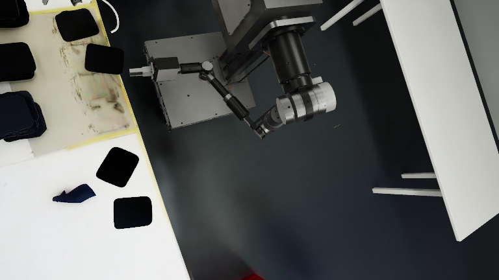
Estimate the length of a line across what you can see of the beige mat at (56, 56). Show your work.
Actual span ≈ 51.0 cm
Opposite edges: (41, 11), (85, 142)
Apparent span = √((85 - 41)² + (142 - 11)²) = 138 px
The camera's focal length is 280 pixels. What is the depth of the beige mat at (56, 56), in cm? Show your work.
Depth = focal length · actual span / apparent span = 280 · 51.0 / 138 = 103.5 cm
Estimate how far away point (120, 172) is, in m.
1.079
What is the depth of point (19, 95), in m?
0.921
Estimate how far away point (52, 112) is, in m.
1.020
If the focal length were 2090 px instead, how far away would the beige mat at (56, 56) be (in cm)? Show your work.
Depth = focal length · actual span / apparent span = 2090 · 51.0 / 138 = 772.4 cm
